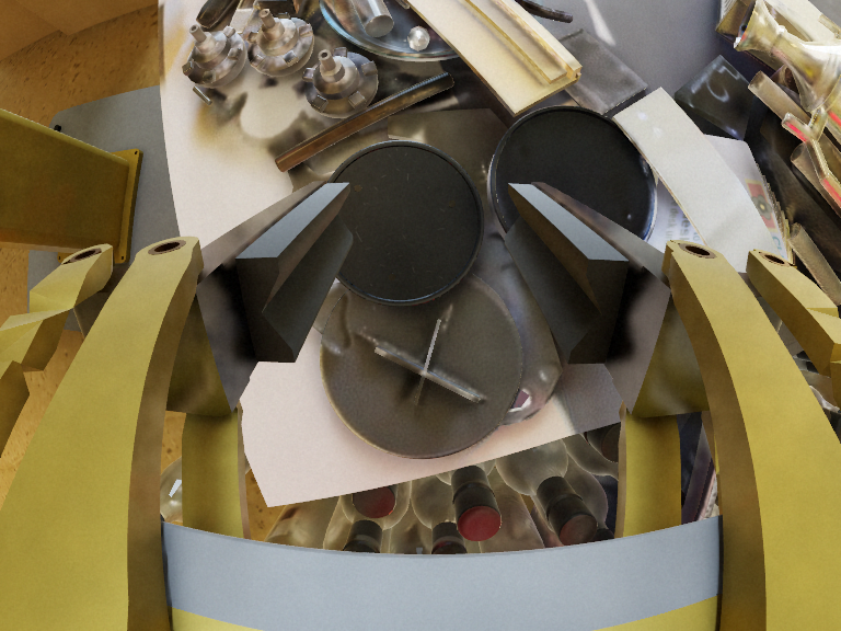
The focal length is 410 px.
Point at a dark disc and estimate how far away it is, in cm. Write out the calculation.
Pixel: (427, 388)
Opposite edges: (323, 383), (522, 355)
Apparent span = √((522 - 323)² + (383 - 355)²) = 201 px
Real span ≈ 9.8 cm
Distance from the camera = focal length × real span / apparent span = 410 × 9.8 / 201 = 20.0 cm
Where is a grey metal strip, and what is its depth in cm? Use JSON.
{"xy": [712, 184], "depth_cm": 14.7}
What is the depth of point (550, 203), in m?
0.095
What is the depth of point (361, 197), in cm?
16.9
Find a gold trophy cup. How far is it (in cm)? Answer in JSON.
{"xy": [753, 26], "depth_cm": 11.3}
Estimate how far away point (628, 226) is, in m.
0.157
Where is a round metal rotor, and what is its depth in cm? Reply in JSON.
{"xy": [340, 76], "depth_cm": 17.0}
